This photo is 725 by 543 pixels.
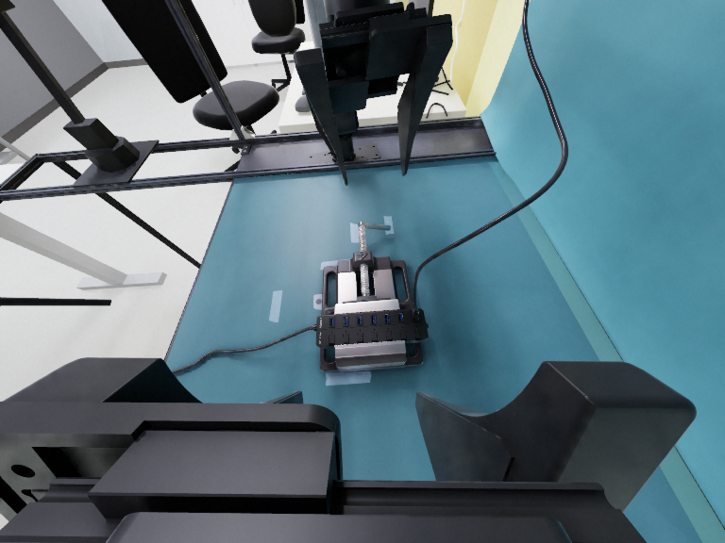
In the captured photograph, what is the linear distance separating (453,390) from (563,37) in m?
0.643

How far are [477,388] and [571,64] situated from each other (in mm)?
575

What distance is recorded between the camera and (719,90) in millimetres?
235

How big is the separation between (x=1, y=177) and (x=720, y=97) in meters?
1.687

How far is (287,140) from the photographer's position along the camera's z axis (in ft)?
2.253

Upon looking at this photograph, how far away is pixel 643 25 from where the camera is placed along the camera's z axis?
0.292m

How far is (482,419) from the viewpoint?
7.0 centimetres

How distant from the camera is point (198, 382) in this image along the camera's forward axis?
35.7 centimetres

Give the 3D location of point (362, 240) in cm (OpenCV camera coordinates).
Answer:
(-0.1, -5.8, 42.0)

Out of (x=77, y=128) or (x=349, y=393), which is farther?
(x=77, y=128)

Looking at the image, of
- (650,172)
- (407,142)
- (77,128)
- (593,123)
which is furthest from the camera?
(77,128)

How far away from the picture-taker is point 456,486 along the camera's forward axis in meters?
0.032

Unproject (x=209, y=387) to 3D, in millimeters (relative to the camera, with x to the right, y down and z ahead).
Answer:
(-244, 186, 352)

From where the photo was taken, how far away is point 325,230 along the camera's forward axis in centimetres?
50.0

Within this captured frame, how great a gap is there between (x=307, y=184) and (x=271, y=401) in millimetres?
568

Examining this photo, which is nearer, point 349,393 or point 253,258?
point 349,393

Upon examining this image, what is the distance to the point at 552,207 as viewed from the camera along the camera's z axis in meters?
0.445
